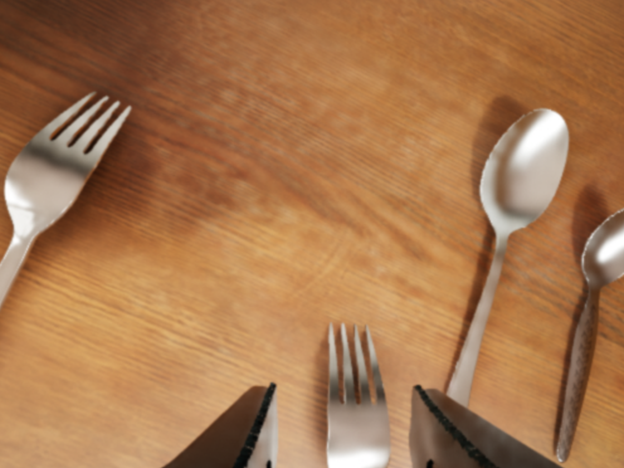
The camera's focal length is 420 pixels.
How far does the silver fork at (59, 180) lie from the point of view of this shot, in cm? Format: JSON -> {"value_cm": 16.1}
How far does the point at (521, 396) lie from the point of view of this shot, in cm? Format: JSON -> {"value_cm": 20.3}
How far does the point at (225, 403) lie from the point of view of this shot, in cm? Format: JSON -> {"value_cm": 17.2}
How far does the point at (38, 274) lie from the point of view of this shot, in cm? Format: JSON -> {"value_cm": 16.8}
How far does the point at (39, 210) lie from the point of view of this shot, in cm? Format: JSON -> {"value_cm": 15.9}
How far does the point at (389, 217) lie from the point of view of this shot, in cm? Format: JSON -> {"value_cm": 20.9}
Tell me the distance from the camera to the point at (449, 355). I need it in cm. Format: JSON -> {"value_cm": 19.9}
